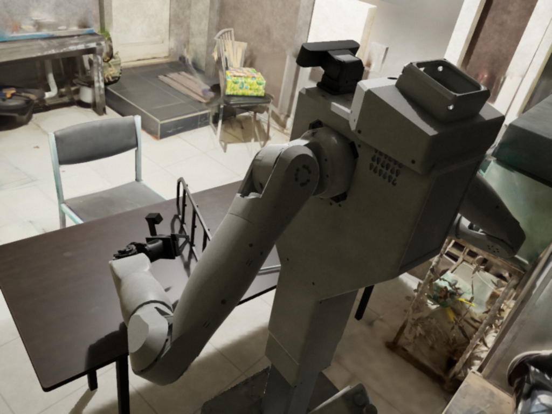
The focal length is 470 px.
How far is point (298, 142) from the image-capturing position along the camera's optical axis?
983mm

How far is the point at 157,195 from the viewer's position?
2.45 metres

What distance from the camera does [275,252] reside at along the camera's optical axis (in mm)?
1674

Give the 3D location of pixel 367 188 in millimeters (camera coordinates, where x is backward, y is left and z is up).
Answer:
(-975, -191, 39)

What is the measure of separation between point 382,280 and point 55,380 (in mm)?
823

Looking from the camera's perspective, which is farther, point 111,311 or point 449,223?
point 111,311

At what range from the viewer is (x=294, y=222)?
1.20 m

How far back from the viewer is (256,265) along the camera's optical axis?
89.2cm

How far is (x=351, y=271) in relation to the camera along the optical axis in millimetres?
1080

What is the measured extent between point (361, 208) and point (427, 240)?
0.16 metres

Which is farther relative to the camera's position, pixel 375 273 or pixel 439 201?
pixel 375 273

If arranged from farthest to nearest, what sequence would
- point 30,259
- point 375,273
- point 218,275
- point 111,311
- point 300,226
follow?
point 30,259 > point 111,311 > point 300,226 > point 375,273 > point 218,275

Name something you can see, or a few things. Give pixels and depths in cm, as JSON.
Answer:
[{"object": "grey chair", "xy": [119, 198], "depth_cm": 239.0}]

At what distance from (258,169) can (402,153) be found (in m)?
0.28

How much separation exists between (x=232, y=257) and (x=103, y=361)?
1.922ft

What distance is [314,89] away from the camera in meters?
1.06

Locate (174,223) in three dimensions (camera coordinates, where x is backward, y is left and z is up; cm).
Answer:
(-172.0, 37.2, -6.0)

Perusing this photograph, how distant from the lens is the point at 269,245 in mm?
908
